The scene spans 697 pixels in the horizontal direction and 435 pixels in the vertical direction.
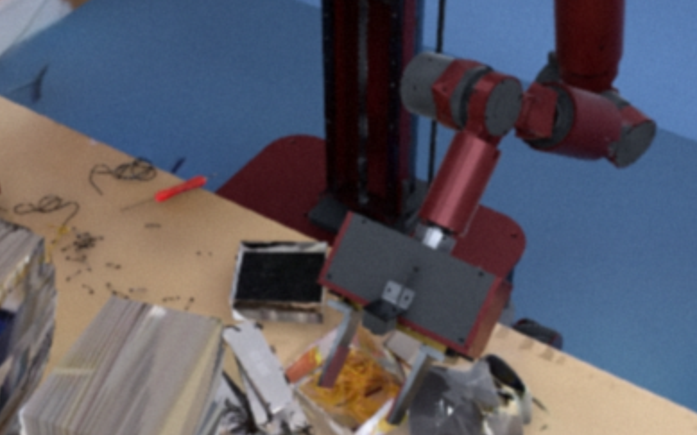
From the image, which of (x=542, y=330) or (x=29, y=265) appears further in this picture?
(x=542, y=330)

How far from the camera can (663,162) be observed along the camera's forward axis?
2.510m

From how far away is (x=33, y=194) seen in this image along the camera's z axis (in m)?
1.317

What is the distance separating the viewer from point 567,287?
7.266 feet

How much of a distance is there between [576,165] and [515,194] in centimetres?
18.4

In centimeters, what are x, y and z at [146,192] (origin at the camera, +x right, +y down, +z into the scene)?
(-25.1, -3.1, 131.8)

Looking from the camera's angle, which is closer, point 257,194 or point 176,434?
point 176,434

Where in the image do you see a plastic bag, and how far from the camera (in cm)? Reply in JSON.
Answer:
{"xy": [470, 426], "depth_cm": 100.1}

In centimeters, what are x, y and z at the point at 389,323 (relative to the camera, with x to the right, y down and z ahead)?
(3.6, 9.2, 91.5)

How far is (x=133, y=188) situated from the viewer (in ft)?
4.340

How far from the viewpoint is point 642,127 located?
3.913 ft

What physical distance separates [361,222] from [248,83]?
6.034 feet

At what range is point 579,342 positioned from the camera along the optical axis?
210.3 cm

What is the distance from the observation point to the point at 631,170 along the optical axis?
248.7cm

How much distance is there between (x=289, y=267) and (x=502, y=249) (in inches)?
27.67

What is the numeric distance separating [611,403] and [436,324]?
262 millimetres

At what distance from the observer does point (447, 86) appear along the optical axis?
963mm

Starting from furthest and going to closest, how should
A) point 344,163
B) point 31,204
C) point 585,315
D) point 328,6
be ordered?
point 585,315
point 344,163
point 328,6
point 31,204
